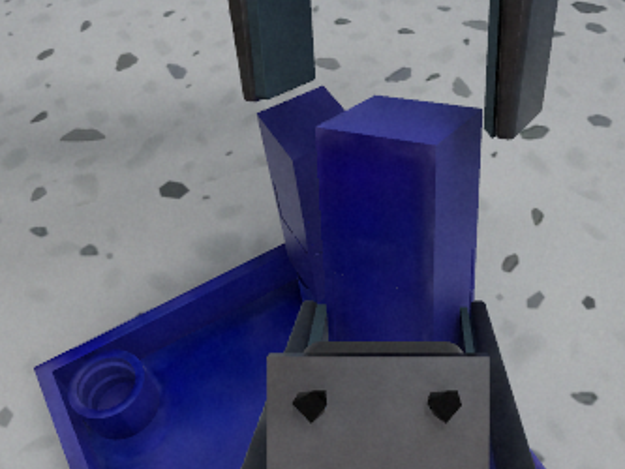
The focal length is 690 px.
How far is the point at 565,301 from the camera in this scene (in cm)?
35.7

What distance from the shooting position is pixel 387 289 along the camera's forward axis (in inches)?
6.57

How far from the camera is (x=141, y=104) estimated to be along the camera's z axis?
18.95 inches

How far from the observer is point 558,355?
339 mm

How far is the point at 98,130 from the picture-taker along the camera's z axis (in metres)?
0.47

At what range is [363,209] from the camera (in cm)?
16.0

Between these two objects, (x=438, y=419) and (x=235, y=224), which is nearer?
(x=438, y=419)

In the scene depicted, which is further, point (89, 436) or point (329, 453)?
point (89, 436)

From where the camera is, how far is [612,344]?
33.9cm

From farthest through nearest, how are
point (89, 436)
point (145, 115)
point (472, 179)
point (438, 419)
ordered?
point (145, 115), point (89, 436), point (472, 179), point (438, 419)

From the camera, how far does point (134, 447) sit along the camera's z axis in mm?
331

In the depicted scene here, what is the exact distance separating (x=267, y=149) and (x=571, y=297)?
0.609ft

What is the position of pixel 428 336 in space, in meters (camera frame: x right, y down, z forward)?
(0.028, 0.025, 0.166)

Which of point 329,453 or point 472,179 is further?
point 472,179

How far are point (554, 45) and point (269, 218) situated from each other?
246 millimetres

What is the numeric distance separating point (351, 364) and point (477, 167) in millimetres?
99

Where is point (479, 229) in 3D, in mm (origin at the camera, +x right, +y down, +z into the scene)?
(96, -3, 391)

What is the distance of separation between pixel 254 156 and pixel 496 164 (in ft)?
0.50

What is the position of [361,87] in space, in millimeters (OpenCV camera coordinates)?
(34, -101, 473)

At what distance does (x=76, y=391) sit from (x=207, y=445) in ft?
0.20

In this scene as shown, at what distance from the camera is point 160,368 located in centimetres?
35.4

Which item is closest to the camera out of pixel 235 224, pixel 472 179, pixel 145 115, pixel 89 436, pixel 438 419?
pixel 438 419
